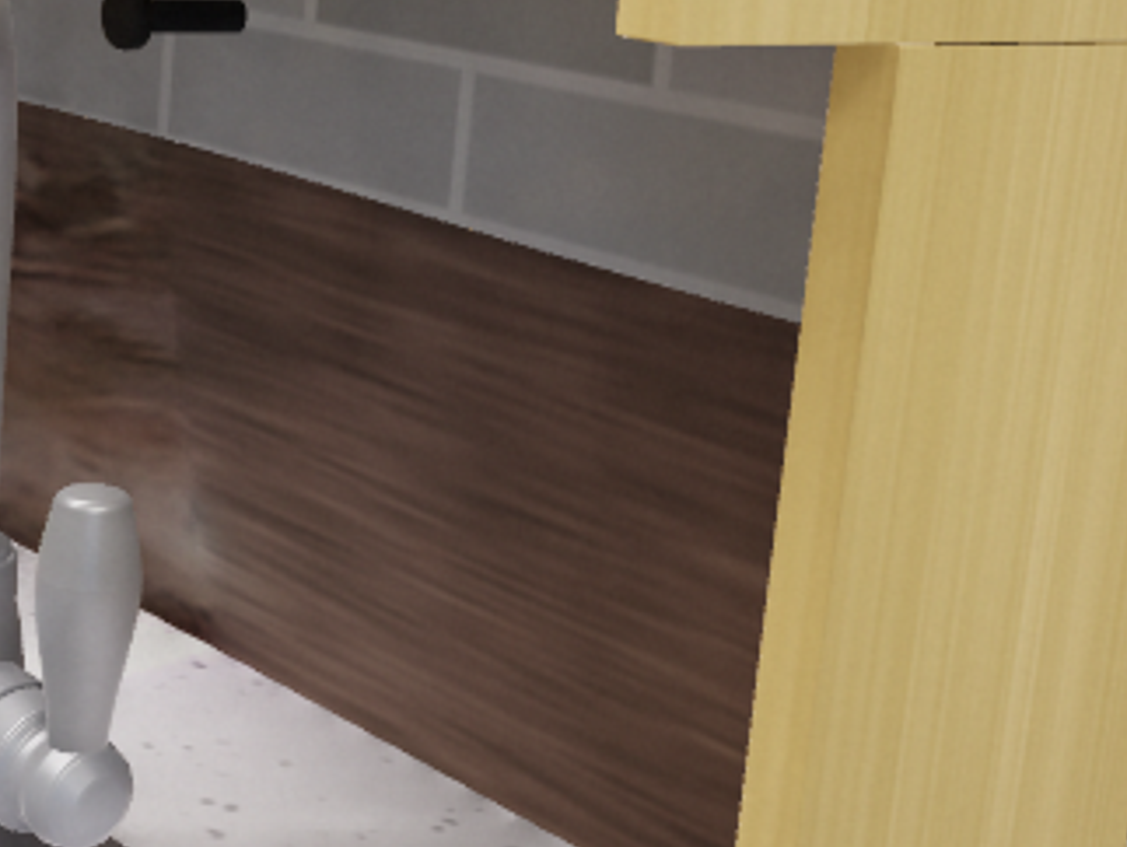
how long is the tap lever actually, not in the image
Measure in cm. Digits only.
5.5

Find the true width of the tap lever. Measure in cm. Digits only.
2.0

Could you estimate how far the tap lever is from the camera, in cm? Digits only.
45.6

